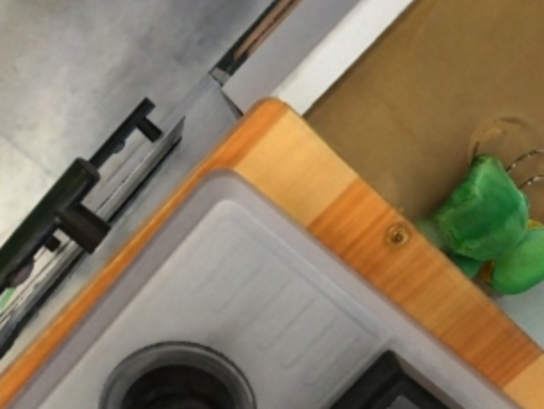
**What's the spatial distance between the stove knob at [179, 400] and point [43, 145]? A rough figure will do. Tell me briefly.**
63cm or so.

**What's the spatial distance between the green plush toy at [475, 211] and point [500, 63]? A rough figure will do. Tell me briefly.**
7cm or so.

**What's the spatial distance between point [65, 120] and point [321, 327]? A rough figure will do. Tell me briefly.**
62cm or so.

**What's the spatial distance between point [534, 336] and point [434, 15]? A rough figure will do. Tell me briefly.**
15cm or so.

